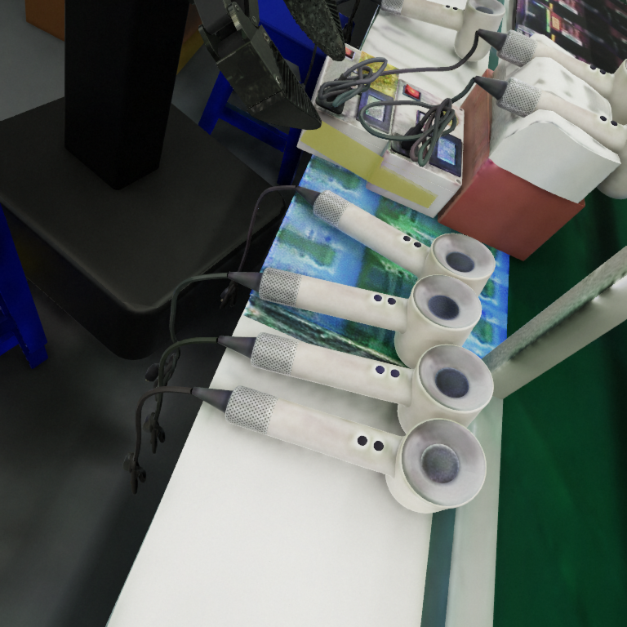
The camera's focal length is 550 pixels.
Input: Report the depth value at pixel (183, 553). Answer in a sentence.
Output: It's roughly 47.3 cm from the lens.
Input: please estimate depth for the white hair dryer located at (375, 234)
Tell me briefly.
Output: Roughly 69.6 cm.
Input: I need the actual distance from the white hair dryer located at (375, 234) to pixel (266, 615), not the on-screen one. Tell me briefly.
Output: Just about 44.2 cm.
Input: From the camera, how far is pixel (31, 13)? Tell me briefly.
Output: Around 192.4 cm.
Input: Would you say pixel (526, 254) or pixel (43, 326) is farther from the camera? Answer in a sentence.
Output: Pixel (43, 326), it's more distant.
